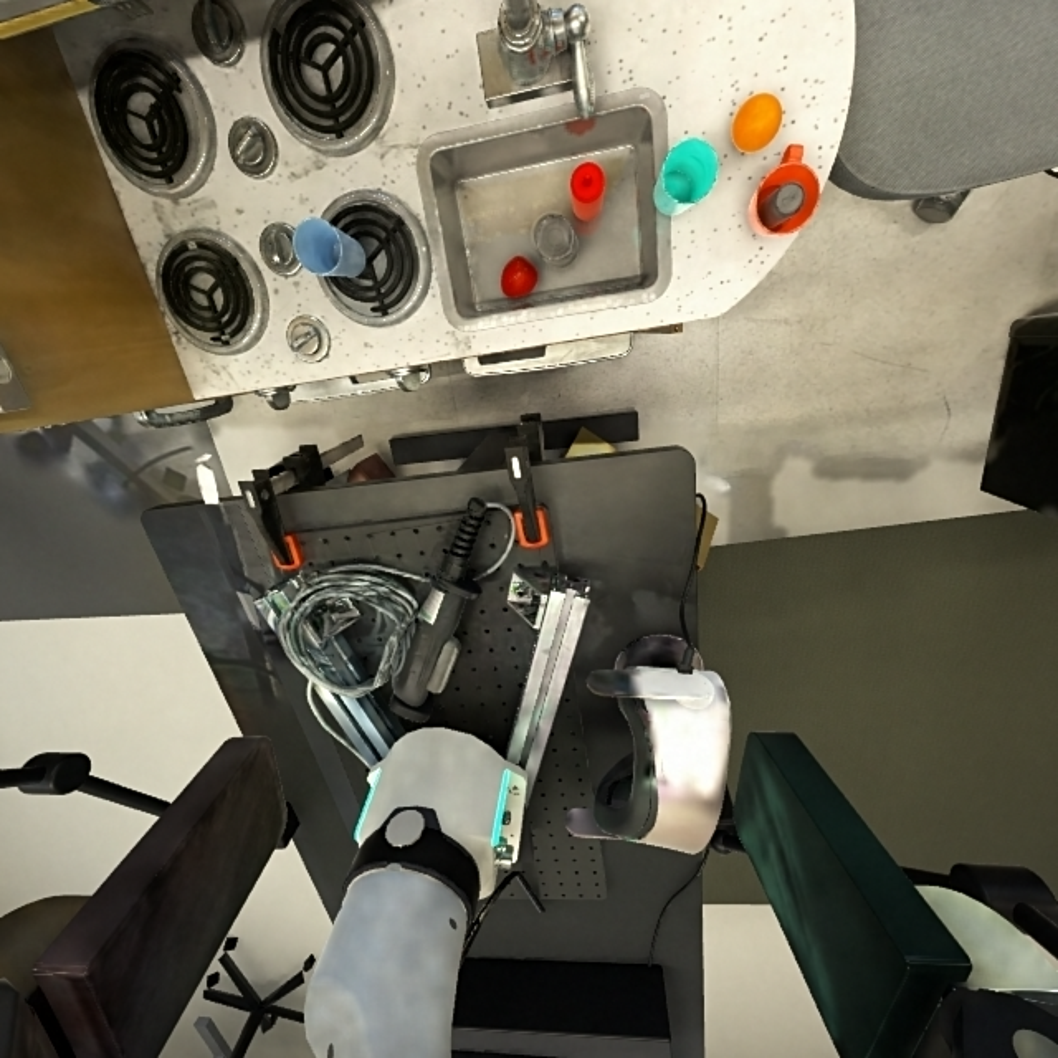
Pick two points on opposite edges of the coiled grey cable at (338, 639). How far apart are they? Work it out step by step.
Physical size ≈ 14.4 cm
Edge pixels: (316, 684), (374, 568)
Size in the image = √((374 - 316)² + (684 - 568)²) = 130 px
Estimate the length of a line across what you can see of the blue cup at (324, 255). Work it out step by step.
Physical size ≈ 4.9 cm
Edge pixels: (312, 274), (341, 231)
Size in the image = √((341 - 312)² + (274 - 231)²) = 52 px
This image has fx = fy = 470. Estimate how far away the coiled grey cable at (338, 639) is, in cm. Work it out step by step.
Depth = focal length × physical size / size in the image = 470 × 14.4 / 130 = 52.1 cm
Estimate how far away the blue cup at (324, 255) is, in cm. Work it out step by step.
Depth = focal length × physical size / size in the image = 470 × 4.9 / 52 = 44.3 cm
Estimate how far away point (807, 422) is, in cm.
106.7
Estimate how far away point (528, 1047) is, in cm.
70.2
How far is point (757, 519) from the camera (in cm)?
116.2
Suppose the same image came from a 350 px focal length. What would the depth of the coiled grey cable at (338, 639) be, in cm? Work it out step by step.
Depth = focal length × physical size / size in the image = 350 × 14.4 / 130 = 38.8 cm
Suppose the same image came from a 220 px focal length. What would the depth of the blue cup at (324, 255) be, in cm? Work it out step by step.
Depth = focal length × physical size / size in the image = 220 × 4.9 / 52 = 20.7 cm
